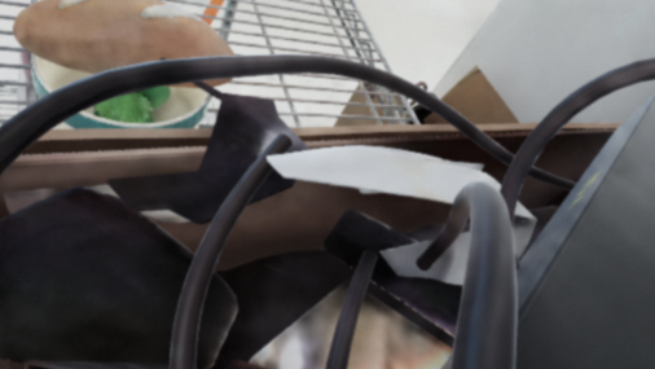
spatial distance the black cable at (177, 356) to the white flat strip at (416, 176): 7.4 cm
less depth (the black cable at (177, 356) vs the white flat strip at (416, 176)): The black cable
viewer distance to the spot at (203, 277): 9.9 cm
spatial distance the spot at (620, 179) to the spot at (641, 193): 0.7 cm
camera range to the spot at (211, 345): 13.2 cm
